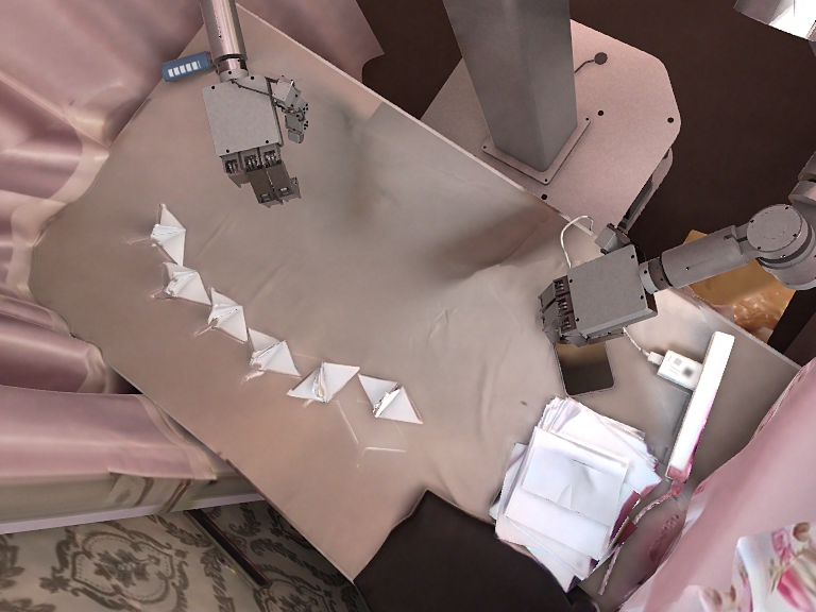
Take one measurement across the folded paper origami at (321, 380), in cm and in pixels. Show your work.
Real size ≈ 5.9 cm
Endpoints: (313, 370), (334, 395)
Apparent size = √((334 - 313)² + (395 - 370)²) = 33 px
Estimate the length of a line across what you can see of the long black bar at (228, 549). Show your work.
Real size ≈ 20.7 cm
Endpoints: (190, 510), (266, 588)
Apparent size = √((266 - 190)² + (588 - 510)²) = 109 px
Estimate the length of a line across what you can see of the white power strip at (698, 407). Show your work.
Real size ≈ 24.4 cm
Endpoints: (670, 493), (724, 333)
Apparent size = √((724 - 670)² + (493 - 333)²) = 169 px
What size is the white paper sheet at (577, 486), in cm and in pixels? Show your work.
Real size ≈ 13.7 cm
Endpoints: (529, 466), (618, 503)
Apparent size = √((618 - 529)² + (503 - 466)²) = 96 px
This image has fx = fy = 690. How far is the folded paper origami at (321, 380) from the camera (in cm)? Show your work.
Depth = focal length · real size / apparent size = 690 · 5.9 / 33 = 123.4 cm
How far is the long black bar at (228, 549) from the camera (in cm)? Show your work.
Depth = focal length · real size / apparent size = 690 · 20.7 / 109 = 131.0 cm
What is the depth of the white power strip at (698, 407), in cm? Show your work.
Depth = focal length · real size / apparent size = 690 · 24.4 / 169 = 99.6 cm
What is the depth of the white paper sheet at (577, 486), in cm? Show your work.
Depth = focal length · real size / apparent size = 690 · 13.7 / 96 = 98.5 cm
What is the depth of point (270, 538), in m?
1.440
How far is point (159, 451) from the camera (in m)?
1.125
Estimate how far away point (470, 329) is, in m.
1.146
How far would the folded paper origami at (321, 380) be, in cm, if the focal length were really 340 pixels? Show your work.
Depth = focal length · real size / apparent size = 340 · 5.9 / 33 = 60.8 cm
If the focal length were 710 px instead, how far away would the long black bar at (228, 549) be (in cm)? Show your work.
Depth = focal length · real size / apparent size = 710 · 20.7 / 109 = 134.8 cm
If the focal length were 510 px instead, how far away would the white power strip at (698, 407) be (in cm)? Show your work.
Depth = focal length · real size / apparent size = 510 · 24.4 / 169 = 73.6 cm
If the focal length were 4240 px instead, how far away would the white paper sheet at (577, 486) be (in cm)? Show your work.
Depth = focal length · real size / apparent size = 4240 · 13.7 / 96 = 605.1 cm
